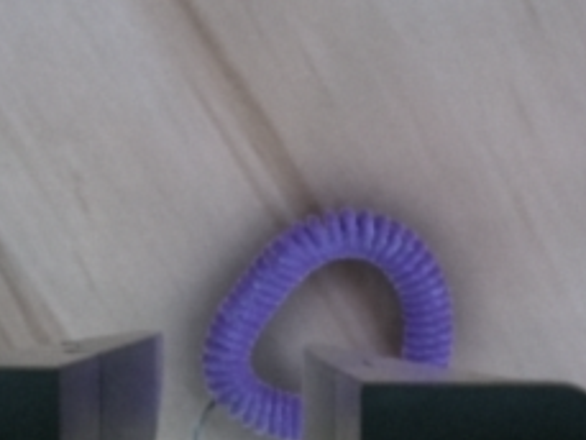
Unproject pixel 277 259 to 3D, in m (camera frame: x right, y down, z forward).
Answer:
(-0.003, 0.008, 0.232)

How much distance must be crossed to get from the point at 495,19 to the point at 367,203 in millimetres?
43

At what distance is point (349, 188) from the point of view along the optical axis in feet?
0.78

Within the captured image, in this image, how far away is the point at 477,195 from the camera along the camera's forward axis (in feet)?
0.78

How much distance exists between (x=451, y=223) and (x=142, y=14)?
0.07 m

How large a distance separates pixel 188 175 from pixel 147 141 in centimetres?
1.0

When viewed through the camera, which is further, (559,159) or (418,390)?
(559,159)

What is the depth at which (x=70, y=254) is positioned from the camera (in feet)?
0.79

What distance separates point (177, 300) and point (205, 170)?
0.03 meters

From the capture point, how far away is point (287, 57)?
0.752 feet

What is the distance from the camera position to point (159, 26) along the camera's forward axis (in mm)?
227

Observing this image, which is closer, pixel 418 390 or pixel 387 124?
pixel 418 390

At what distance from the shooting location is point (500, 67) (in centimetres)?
23.0

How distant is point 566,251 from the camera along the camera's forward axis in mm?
242

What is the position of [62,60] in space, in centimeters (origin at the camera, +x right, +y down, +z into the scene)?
(-4.4, -3.1, 22.9)

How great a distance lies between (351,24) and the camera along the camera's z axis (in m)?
0.23

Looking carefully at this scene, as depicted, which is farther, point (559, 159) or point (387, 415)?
point (559, 159)
